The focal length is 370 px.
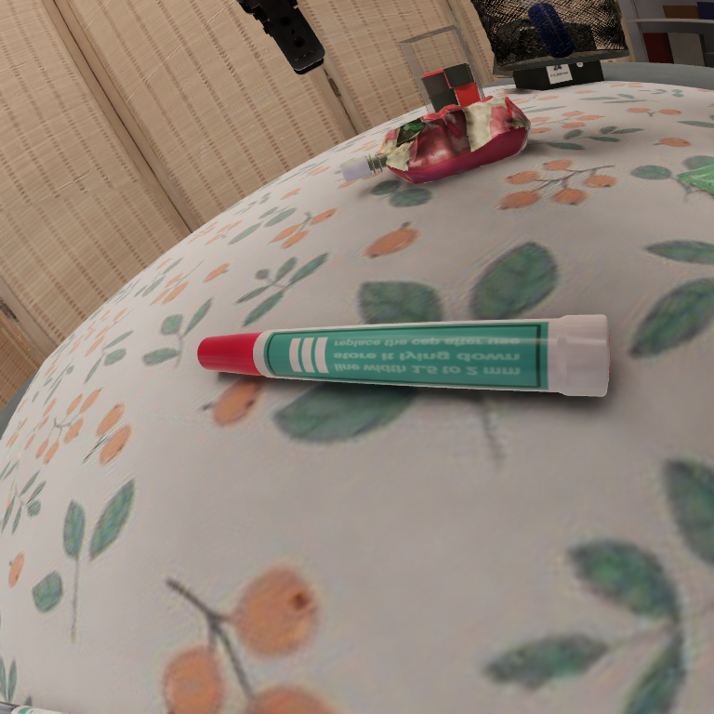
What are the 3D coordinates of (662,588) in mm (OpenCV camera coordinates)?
(51, 39, 37)

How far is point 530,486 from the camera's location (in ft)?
0.209

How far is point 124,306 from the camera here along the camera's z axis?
36.1cm

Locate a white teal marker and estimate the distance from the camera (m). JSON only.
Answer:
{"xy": [449, 346], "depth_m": 0.080}

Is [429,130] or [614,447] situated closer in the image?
[614,447]

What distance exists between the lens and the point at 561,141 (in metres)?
0.187

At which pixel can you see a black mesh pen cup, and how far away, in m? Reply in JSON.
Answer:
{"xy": [496, 48], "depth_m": 0.144}

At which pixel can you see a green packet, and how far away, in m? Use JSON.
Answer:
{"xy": [702, 174], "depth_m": 0.102}

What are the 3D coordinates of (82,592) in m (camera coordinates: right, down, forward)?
(-0.097, 0.084, 0.086)

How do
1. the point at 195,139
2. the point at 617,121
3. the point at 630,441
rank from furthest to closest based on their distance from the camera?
the point at 195,139
the point at 617,121
the point at 630,441

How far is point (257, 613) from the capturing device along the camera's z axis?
0.066m

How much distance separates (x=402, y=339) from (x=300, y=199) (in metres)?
0.278

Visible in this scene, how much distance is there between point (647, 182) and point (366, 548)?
7.20 inches

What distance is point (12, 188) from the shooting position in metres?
0.445

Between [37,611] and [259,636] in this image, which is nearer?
[259,636]

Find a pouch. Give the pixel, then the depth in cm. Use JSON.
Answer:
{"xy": [468, 131], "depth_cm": 18.8}

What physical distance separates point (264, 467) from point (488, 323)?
0.070 meters

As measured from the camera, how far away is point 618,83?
28.9 centimetres

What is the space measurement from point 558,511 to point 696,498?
2.9 centimetres

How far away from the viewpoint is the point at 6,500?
16.8cm

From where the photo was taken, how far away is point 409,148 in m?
0.204
